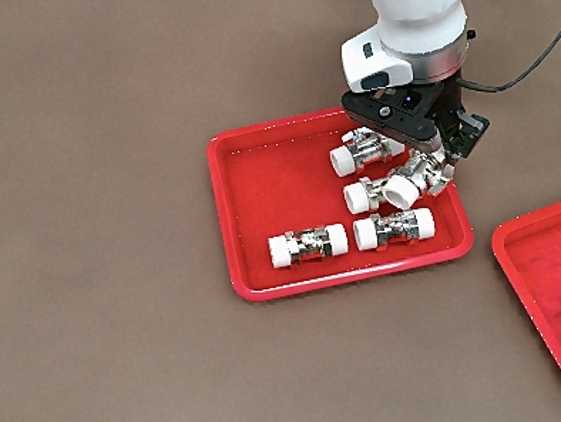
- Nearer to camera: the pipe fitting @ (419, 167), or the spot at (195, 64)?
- the pipe fitting @ (419, 167)
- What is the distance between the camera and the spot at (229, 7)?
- approximately 104.5 centimeters
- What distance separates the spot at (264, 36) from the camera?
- approximately 101.8 centimeters
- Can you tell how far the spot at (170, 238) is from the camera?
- approximately 87.6 centimeters
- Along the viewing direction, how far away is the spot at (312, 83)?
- approximately 97.7 centimeters
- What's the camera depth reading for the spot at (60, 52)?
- approximately 101.5 centimeters
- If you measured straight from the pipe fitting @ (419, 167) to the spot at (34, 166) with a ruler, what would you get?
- approximately 58.1 centimeters
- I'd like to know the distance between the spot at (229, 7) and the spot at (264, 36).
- approximately 9.0 centimeters
